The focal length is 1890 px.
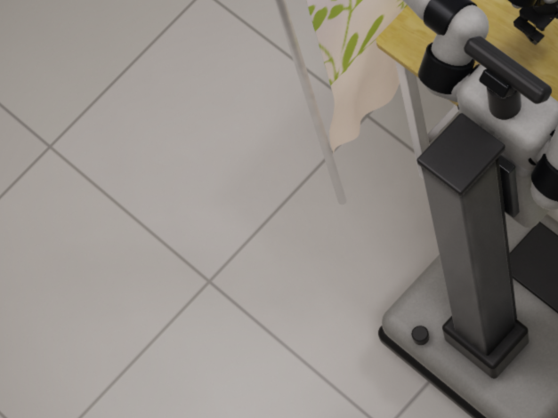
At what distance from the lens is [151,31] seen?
5101 millimetres

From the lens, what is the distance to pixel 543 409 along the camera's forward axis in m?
4.324

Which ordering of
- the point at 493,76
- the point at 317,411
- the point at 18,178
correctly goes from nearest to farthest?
the point at 493,76, the point at 317,411, the point at 18,178

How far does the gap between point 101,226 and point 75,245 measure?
8.6cm

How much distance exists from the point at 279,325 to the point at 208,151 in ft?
1.723

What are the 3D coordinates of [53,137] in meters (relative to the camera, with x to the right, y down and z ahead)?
(-0.601, -0.191, 5.020)

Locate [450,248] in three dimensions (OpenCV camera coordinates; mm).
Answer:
(345, 80, 3805)

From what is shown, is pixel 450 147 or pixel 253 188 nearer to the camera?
pixel 450 147

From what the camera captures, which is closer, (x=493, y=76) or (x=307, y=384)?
(x=493, y=76)

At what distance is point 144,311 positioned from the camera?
15.688 feet

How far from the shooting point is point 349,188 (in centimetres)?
482.8

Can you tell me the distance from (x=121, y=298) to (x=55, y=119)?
0.559m

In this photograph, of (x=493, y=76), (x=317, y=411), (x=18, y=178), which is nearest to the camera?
(x=493, y=76)

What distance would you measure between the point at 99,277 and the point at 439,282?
0.913 metres

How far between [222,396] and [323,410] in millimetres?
254

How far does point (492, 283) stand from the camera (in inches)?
156.22

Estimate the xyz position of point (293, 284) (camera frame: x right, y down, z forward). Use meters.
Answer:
(0.036, 0.189, 4.749)

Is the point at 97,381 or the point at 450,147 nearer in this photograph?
the point at 450,147

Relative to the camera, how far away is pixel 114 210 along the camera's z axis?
490.7cm

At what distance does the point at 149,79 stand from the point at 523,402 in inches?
54.96

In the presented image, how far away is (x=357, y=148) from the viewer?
191.68 inches

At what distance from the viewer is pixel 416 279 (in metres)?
4.510

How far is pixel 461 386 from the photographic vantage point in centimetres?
438.7
